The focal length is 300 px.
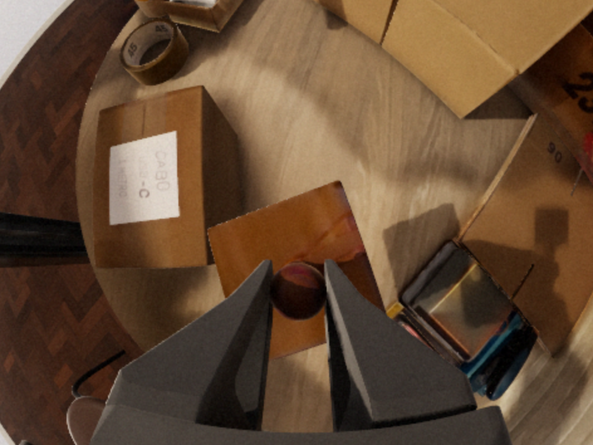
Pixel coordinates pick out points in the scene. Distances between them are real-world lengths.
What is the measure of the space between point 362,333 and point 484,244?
0.313 metres

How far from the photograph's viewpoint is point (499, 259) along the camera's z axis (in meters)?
0.297

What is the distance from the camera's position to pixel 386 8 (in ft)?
0.893

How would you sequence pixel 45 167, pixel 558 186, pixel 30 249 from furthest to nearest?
pixel 45 167, pixel 30 249, pixel 558 186

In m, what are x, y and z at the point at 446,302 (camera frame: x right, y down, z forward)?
(0.171, 0.093, 0.305)

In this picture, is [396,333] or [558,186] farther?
[558,186]

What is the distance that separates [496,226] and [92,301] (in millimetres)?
1479

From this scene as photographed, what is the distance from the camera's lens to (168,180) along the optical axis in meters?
0.216

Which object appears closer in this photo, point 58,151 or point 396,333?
point 396,333

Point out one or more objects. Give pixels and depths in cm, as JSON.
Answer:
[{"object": "brown packing tape roll", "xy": [167, 58], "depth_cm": 32.1}, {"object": "small brown box", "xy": [150, 172], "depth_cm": 21.7}]

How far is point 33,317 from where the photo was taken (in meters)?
1.137

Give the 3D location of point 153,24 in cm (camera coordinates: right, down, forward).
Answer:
(-20.4, -27.8, 32.4)

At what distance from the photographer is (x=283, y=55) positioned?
1.156ft

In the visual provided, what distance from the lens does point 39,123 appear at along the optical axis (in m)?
1.207

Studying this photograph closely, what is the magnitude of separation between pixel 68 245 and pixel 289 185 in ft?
2.137

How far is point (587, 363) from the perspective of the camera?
0.222m

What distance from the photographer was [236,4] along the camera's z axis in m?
0.354

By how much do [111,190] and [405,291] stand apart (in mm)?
318
